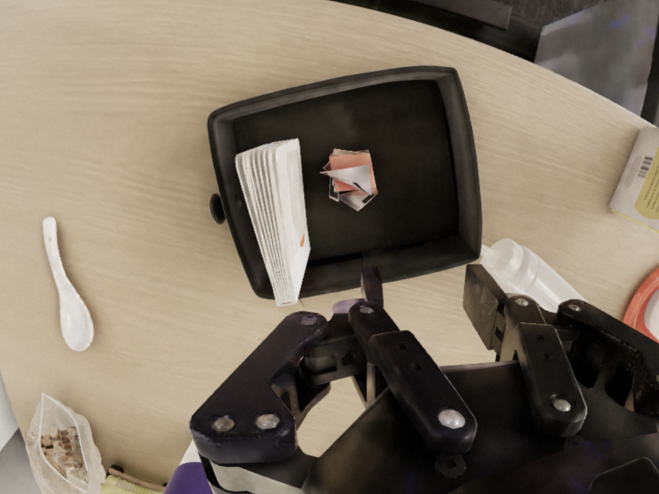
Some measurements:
is the camera less than 0.3 meters away from the spot at column 129, row 334
Return a boolean. False
is the camera less than 0.18 meters away from the clear plastic bag at column 69, row 432
Return a boolean. False
is the camera less than 0.83 meters away from the white spoon at column 77, row 319
Return a boolean. True
is the camera less than 0.67 meters away from the spot at column 479, row 102
Return a boolean. True
